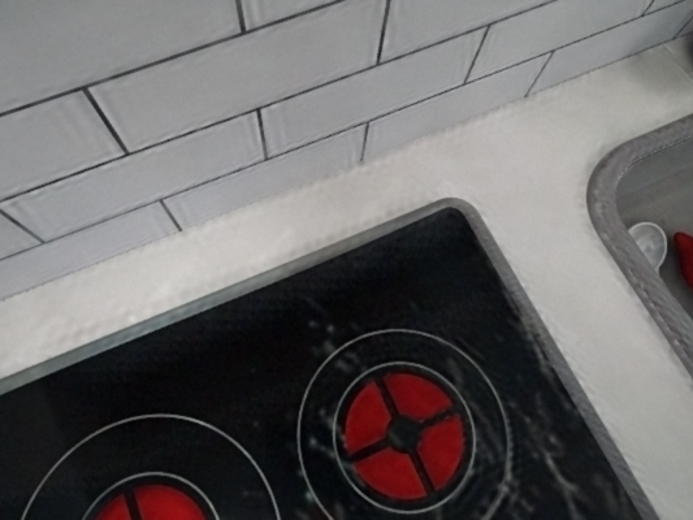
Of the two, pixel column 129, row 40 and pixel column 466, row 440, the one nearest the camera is pixel column 129, row 40.
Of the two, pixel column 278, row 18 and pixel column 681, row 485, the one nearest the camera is pixel column 278, row 18.
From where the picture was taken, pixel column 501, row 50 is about 0.224 metres away.
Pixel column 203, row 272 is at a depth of 0.238 metres.
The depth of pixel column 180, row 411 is 0.213 metres.
